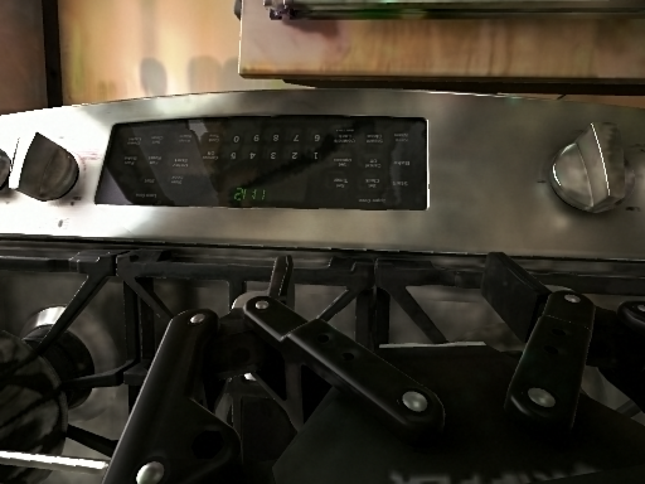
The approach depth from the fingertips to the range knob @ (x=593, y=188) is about 0.078 m.
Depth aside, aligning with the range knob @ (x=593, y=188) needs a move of 0.159 m right and 0.016 m up.
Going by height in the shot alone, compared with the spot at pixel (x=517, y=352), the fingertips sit higher.
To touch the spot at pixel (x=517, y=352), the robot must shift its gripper 0.145 m right, 0.134 m down and 0.092 m forward.
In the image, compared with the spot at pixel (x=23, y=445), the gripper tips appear higher.
